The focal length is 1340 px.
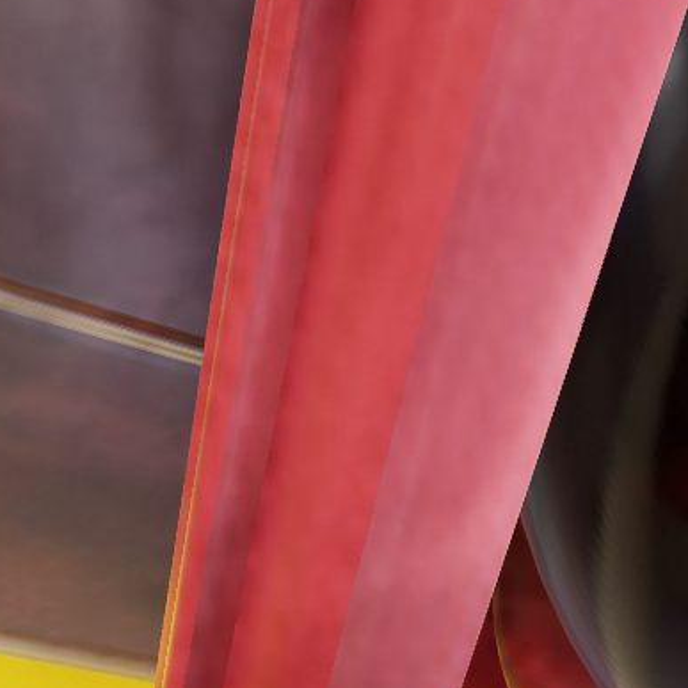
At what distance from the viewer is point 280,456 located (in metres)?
0.056

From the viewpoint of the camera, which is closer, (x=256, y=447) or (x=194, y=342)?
(x=256, y=447)

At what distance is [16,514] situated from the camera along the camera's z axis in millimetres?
174

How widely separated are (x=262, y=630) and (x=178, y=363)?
0.345 feet

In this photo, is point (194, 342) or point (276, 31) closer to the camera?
point (276, 31)

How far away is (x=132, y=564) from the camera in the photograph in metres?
0.183

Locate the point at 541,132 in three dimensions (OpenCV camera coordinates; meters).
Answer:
(0.007, -0.007, 0.046)

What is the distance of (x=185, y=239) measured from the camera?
0.502 feet

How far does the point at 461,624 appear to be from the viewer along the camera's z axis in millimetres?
59

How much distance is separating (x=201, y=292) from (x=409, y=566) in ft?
0.346

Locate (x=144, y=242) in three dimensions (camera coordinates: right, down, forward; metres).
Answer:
(-0.023, -0.012, 0.152)

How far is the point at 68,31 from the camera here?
136mm

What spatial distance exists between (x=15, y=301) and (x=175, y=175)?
0.99 inches

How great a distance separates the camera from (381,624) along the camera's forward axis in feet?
0.186

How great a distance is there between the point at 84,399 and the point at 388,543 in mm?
115

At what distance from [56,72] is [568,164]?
0.334ft

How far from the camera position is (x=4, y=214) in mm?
147

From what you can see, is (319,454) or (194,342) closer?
(319,454)

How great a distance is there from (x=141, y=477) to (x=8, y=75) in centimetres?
5.8

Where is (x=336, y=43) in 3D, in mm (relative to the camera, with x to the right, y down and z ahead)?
(0, -11, 48)

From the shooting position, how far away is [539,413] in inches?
2.13
